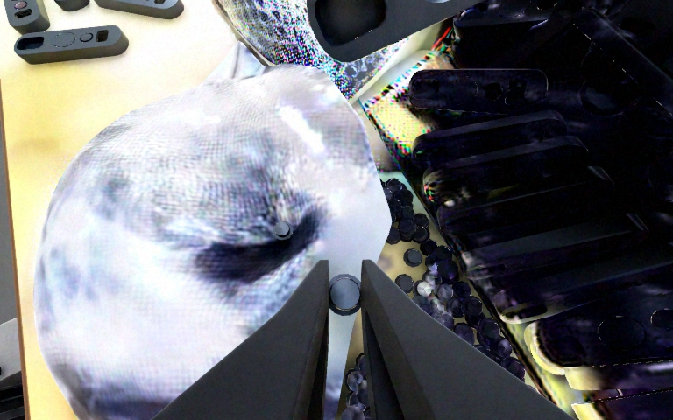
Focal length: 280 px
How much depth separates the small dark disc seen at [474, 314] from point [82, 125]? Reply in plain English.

58 mm more distance.

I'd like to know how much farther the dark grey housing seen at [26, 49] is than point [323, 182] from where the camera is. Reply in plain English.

Roughly 83 mm farther from the camera.

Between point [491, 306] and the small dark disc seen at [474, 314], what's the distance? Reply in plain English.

Roughly 16 mm in a straight line.

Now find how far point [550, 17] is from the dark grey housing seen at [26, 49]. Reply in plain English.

Roughly 415 mm.

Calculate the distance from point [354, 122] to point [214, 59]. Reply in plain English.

~175 mm

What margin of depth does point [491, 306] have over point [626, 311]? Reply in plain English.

40 mm behind.

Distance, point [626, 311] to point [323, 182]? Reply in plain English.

~166 mm

